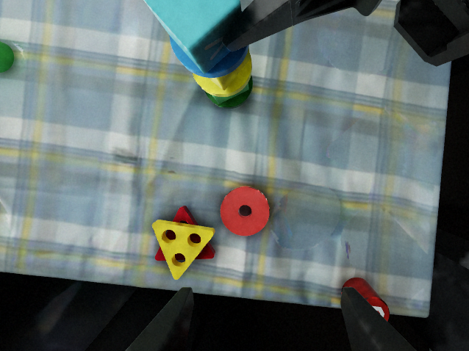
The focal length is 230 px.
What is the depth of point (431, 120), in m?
0.210
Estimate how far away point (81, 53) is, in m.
0.210
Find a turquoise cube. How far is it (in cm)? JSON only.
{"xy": [179, 5], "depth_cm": 9.5}
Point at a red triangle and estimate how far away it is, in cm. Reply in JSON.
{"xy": [189, 219], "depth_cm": 20.4}
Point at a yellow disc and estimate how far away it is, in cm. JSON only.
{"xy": [246, 70], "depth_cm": 16.4}
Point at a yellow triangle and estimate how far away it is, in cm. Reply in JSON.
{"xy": [170, 248], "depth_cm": 19.6}
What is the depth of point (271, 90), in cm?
21.0
